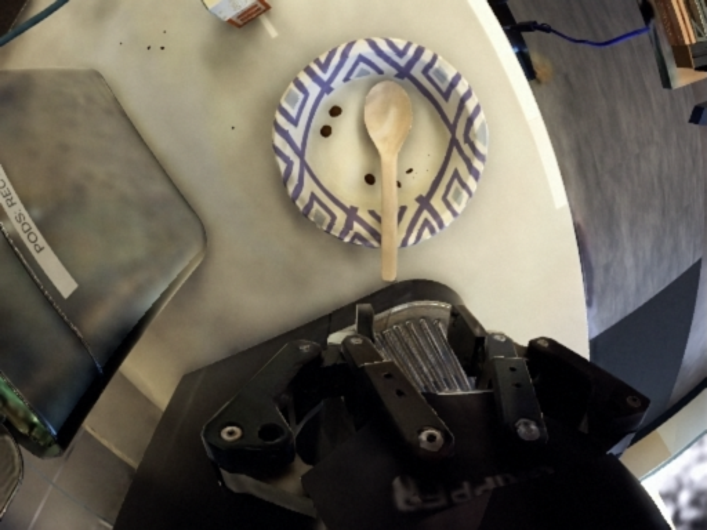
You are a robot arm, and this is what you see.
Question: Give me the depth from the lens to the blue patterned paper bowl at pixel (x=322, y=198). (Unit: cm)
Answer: 23.7 cm

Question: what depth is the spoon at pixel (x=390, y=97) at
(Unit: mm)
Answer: 216 mm

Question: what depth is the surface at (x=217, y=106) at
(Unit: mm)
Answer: 221 mm

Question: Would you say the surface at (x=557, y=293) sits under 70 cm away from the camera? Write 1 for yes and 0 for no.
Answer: 1

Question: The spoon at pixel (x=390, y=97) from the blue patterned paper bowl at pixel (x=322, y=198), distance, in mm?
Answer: 93 mm

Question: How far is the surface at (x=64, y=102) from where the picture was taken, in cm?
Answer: 14.8 cm

